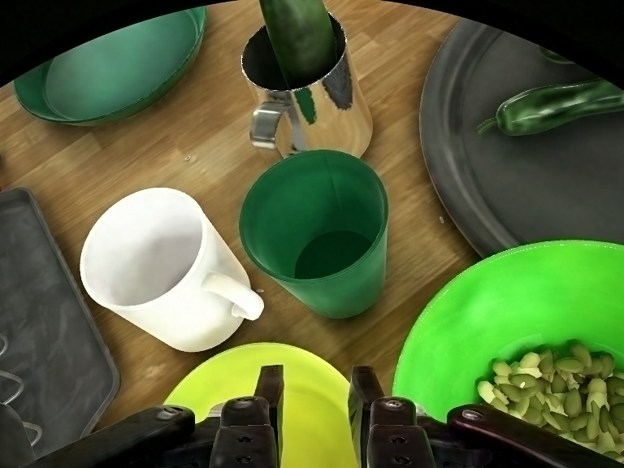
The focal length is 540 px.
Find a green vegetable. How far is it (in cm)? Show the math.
Location: (608, 97)
Edges: (543, 87), (553, 127)
Size in pixels = √((553 − 543)² + (127 − 87)²) = 41 px
Real size ≈ 2.6 cm
Depth = focal length × real size ÷ size in pixels = 540 × 2.6 ÷ 41 = 34.2 cm
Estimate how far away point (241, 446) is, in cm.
10.5
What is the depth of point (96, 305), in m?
0.37
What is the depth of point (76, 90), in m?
0.48
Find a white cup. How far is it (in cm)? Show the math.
Location: (156, 245)
Edges: (112, 205), (212, 346)
Size in pixels = √((212 − 112)² + (346 − 205)²) = 173 px
Real size ≈ 10.1 cm
Depth = focal length × real size ÷ size in pixels = 540 × 10.1 ÷ 173 = 31.5 cm
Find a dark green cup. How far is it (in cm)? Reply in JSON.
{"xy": [318, 210], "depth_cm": 32.5}
